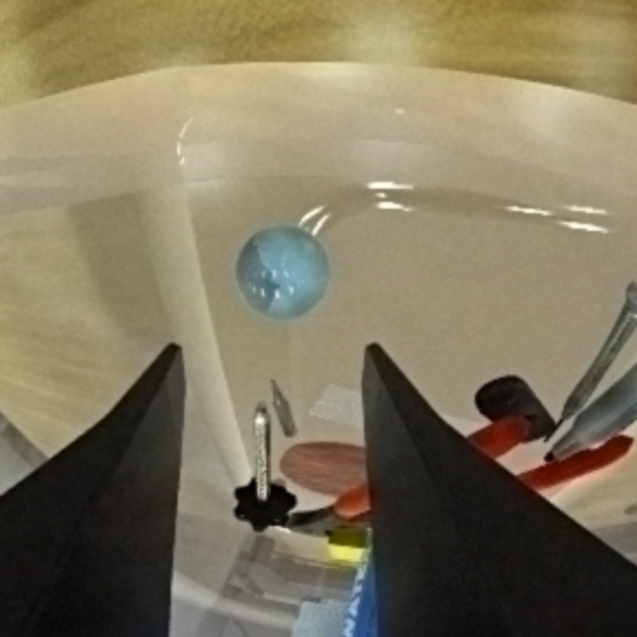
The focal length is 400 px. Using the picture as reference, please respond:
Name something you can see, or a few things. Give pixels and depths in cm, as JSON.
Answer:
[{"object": "small light blue ball", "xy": [285, 291], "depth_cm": 9.0}, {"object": "threaded rod", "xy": [260, 504], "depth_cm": 21.1}]

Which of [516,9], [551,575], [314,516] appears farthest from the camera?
[314,516]

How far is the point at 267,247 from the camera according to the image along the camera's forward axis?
0.089 metres

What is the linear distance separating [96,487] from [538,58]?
0.363ft

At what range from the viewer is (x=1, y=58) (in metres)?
0.078

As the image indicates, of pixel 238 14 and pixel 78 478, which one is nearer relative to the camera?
pixel 78 478

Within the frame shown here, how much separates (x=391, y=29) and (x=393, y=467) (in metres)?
0.085

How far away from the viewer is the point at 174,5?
0.067m

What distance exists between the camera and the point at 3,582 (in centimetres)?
2.9

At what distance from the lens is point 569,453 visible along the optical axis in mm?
144

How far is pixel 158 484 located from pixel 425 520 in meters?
0.047

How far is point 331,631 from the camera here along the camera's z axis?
0.258 m

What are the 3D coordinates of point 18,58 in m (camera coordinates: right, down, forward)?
(-0.090, -0.074, 0.078)

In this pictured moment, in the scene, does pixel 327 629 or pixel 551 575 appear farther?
pixel 327 629

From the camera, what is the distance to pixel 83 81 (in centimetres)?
8.3

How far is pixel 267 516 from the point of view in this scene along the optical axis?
0.210 m

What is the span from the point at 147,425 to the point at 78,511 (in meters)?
0.023

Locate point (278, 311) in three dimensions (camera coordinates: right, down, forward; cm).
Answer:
(-0.9, -0.2, 9.3)
